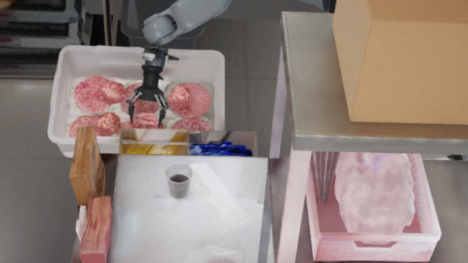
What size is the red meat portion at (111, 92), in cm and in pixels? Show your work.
Physical size ~ 7.8 cm
Edges: (101, 92), (125, 92)
Apparent size = 125 - 101 = 24 px
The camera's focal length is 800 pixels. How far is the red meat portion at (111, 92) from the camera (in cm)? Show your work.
Depth = focal length * physical size / apparent size = 800 * 7.8 / 24 = 260.0 cm
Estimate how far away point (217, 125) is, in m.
2.520
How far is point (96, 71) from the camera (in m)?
2.710
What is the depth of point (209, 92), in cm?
267.2
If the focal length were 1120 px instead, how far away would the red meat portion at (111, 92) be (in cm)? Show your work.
Depth = focal length * physical size / apparent size = 1120 * 7.8 / 24 = 364.0 cm
